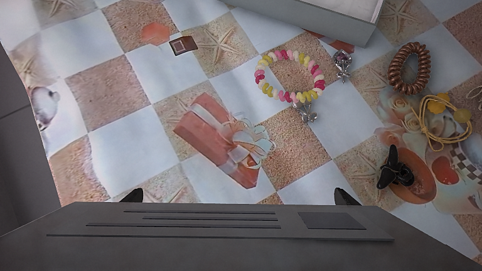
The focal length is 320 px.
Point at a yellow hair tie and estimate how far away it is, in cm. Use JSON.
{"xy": [435, 103], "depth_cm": 32.4}
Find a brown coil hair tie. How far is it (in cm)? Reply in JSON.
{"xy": [409, 47], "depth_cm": 33.5}
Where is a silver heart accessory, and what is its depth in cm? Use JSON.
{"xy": [348, 60], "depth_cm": 33.9}
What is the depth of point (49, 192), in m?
0.833
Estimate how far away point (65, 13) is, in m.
0.356
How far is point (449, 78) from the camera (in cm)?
33.7
